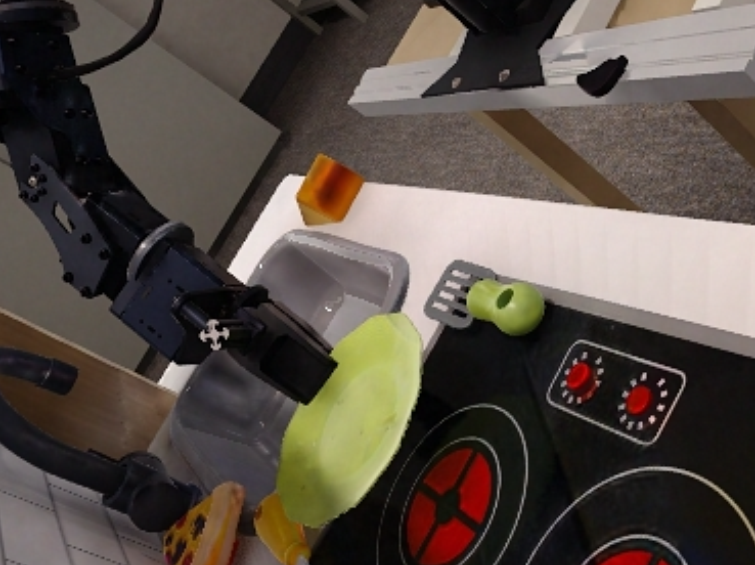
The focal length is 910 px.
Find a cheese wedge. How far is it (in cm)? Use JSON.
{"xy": [334, 201], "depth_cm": 62.9}
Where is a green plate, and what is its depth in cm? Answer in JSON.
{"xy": [369, 400], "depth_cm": 40.1}
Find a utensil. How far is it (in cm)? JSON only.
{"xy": [285, 545], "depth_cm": 43.5}
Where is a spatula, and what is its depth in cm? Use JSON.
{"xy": [496, 303], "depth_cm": 39.2}
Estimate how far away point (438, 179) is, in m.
1.92
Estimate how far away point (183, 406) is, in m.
0.68
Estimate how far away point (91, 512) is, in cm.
56.3
